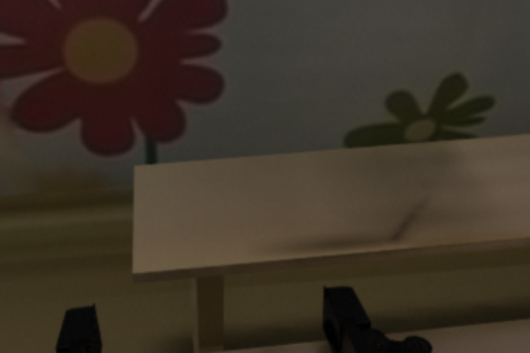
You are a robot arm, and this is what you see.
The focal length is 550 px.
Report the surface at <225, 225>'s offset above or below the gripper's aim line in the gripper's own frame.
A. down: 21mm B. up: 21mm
B
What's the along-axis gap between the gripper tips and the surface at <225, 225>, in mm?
16mm.
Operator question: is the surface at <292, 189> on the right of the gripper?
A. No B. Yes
B
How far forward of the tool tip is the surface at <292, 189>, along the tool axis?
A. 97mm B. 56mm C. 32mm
C
